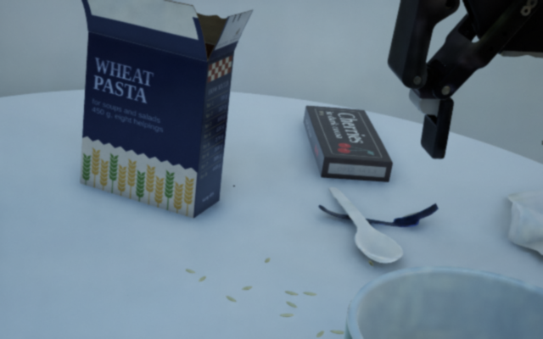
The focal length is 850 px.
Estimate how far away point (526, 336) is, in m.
0.417
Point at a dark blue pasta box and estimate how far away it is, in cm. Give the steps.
Location: (174, 152)
Opposite edges: (84, 98), (227, 114)
Size in the image = √((227 - 84)² + (114 - 98)²) = 144 px
Actual size ≈ 11.4 cm
Depth = focal length · actual size / size in the image = 850 · 11.4 / 144 = 67.3 cm
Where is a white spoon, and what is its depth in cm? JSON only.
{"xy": [389, 249], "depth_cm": 62.3}
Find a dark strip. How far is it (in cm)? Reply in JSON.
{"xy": [411, 219], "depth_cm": 68.0}
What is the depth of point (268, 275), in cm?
58.1
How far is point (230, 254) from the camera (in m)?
0.604
